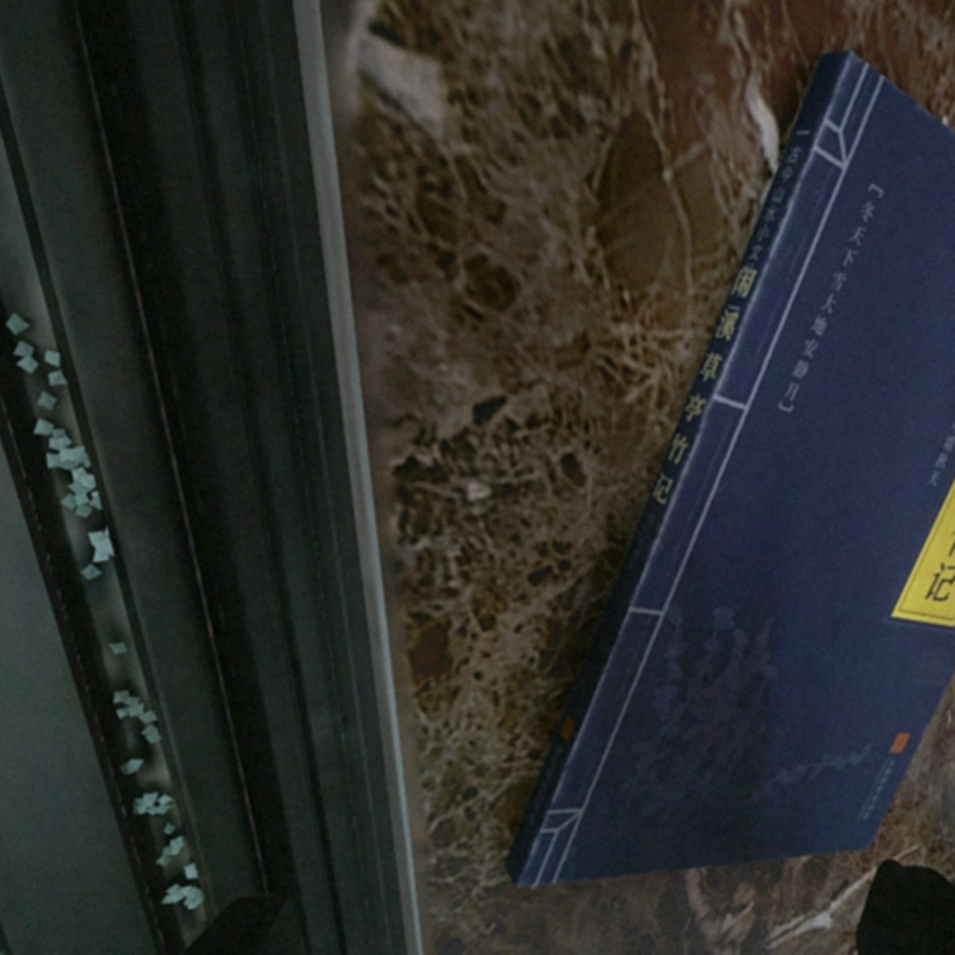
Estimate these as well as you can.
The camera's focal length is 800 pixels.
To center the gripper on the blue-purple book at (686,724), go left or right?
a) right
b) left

a)

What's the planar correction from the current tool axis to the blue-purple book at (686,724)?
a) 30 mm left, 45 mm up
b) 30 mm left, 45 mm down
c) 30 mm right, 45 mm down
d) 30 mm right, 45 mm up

c)

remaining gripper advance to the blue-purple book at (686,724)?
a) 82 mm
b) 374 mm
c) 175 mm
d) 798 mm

a)

